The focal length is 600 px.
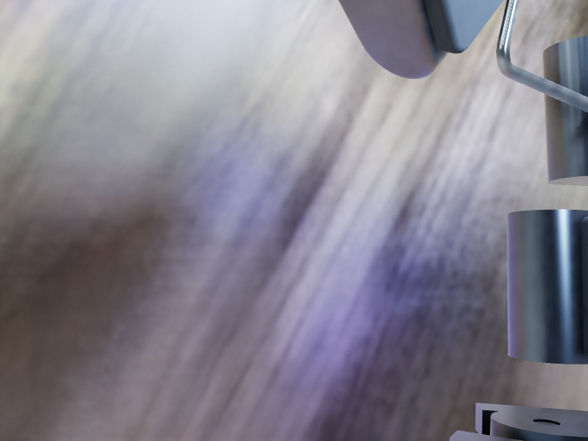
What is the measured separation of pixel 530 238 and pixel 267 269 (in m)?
0.07

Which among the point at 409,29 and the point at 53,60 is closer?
the point at 409,29

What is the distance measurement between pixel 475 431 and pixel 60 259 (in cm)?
11.1

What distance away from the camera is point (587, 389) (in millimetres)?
167

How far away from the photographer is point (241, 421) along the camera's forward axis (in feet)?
0.45

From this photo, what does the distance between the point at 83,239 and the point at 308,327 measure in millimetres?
55

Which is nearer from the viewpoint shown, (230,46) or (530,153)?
(230,46)

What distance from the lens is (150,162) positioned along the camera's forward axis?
0.439 feet

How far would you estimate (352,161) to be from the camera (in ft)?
0.48

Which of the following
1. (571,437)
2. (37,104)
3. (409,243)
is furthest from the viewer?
(409,243)

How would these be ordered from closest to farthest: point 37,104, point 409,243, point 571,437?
point 571,437, point 37,104, point 409,243

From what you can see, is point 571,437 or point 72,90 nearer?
point 571,437

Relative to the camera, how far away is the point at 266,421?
0.14 metres

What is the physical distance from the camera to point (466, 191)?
15.7 centimetres

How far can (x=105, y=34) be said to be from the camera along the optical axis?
0.13 meters

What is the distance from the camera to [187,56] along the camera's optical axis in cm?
13.7

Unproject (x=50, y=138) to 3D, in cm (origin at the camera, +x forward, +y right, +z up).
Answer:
(12.8, -5.2, 1.8)

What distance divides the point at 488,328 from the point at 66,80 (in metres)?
0.12

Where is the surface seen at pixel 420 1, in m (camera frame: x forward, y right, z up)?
(0.075, 0.016, 0.027)

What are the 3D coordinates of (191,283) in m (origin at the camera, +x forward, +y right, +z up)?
(0.136, -0.023, -0.014)

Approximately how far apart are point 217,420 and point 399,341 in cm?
4.8

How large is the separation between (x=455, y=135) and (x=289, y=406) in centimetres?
8.0

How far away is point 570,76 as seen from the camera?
9.7 cm
